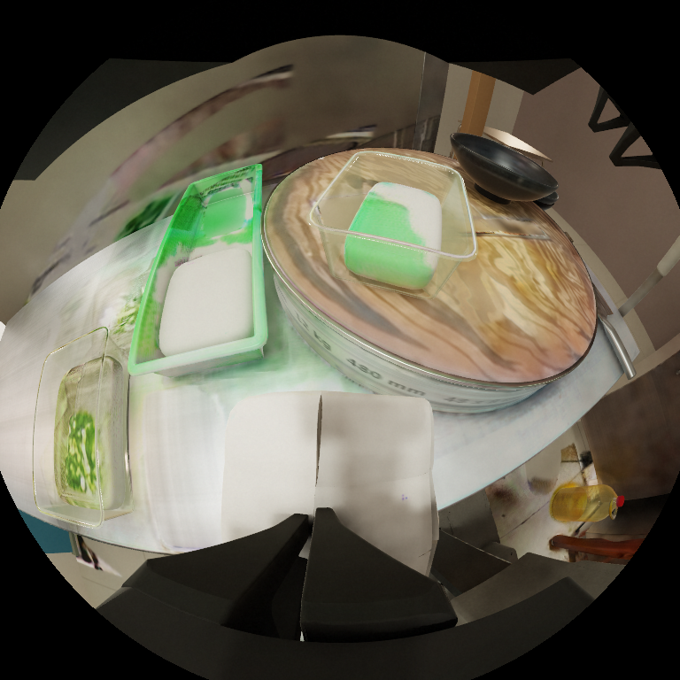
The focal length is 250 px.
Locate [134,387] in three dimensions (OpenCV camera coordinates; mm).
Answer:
(-257, 59, 235)

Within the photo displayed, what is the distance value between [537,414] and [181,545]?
1.341 ft

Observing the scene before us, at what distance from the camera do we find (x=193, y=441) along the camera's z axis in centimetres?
21.0

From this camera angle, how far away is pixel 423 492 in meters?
0.086

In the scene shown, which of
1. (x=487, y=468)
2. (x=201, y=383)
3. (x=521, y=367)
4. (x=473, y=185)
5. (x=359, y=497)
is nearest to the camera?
(x=359, y=497)

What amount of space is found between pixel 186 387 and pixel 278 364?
11.1 cm

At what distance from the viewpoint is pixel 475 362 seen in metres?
0.164

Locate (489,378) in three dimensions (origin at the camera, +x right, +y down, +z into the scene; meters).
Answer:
(0.108, 0.028, 0.158)

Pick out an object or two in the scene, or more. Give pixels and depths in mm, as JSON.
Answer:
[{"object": "steel cleaver", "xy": [601, 309], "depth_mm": 286}, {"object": "clear plastic tub", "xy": [366, 170], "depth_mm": 236}, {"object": "green plastic tray", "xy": [232, 211], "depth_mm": 397}, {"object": "yellow oil bottle", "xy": [566, 500], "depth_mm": 650}, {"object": "black bowl", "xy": [496, 182], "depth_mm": 235}]

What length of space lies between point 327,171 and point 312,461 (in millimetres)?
372

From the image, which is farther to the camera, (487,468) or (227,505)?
(487,468)

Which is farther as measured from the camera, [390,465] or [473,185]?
[473,185]

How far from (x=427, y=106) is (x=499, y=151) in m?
0.219

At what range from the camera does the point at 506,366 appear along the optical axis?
0.162 m

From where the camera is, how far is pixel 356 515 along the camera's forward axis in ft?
0.242

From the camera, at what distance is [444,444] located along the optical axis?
21.1cm

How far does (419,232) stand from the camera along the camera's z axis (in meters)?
0.184

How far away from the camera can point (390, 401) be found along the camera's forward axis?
94mm
